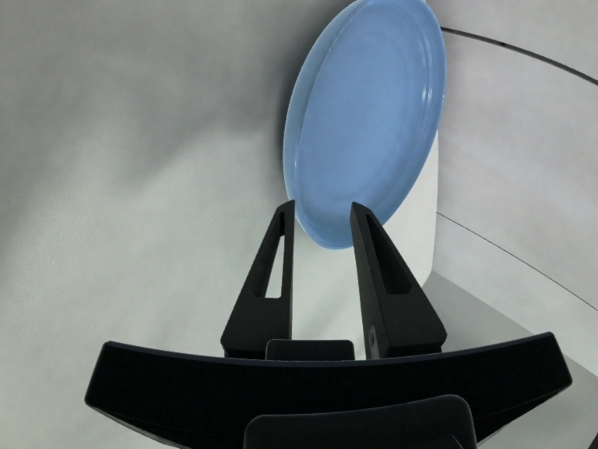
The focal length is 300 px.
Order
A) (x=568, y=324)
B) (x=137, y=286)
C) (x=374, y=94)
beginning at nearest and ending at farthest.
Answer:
(x=137, y=286), (x=374, y=94), (x=568, y=324)

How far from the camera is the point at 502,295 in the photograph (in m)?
0.622

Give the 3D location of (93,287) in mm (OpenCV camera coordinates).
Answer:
(-100, 31, 118)

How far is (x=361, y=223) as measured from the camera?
10.9 cm

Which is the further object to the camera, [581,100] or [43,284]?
[581,100]

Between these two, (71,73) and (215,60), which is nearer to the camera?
(71,73)

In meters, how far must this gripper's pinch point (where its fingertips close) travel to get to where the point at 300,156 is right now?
0.062

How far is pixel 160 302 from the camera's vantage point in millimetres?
155

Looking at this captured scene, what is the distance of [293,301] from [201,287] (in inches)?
4.66

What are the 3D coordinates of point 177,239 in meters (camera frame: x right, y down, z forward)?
(-0.064, 0.008, 0.145)

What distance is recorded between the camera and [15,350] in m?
0.091

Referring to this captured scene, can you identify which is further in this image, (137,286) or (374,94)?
(374,94)

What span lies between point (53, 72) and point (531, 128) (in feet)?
1.205

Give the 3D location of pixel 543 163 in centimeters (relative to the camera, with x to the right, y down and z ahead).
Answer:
(27.7, -6.9, 24.9)

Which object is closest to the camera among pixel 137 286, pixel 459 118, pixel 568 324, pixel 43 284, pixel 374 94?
pixel 43 284

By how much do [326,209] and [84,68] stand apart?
0.182 m

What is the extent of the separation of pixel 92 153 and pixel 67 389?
0.147m

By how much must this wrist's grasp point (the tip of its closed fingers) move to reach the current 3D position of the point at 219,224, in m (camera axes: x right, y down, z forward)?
(-0.055, 0.005, 0.037)

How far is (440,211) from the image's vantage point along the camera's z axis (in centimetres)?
54.0

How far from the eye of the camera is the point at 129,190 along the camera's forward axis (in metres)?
0.114

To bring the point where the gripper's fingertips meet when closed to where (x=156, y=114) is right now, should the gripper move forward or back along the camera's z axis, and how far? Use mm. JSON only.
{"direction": "back", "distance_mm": 19}

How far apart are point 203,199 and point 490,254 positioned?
58.3 centimetres

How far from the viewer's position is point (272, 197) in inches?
7.26

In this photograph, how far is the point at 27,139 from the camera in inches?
2.80

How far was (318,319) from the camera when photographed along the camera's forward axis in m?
0.343

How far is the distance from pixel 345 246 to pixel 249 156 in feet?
0.357

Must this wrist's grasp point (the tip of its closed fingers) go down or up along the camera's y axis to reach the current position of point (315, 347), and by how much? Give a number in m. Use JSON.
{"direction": "down", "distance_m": 0.030}
